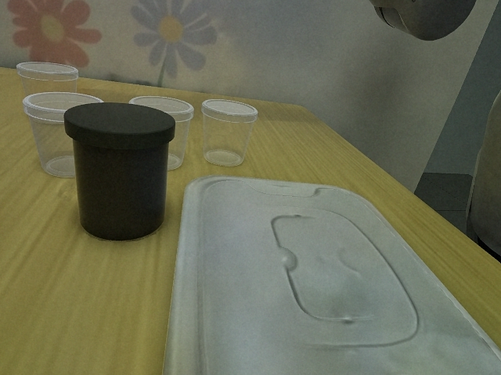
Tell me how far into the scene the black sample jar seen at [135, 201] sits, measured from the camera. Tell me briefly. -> Somewhere near 19.6 cm.
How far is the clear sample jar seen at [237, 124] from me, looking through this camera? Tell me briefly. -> 31.3 cm, roughly.
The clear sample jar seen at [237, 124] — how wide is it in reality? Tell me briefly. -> Roughly 4.7 cm.
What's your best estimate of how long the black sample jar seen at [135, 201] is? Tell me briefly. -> Maybe 8.9 cm.
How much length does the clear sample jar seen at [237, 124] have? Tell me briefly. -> close to 7.3 cm
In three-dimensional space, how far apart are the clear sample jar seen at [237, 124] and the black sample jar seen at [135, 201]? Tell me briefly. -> 14.8 cm or so.
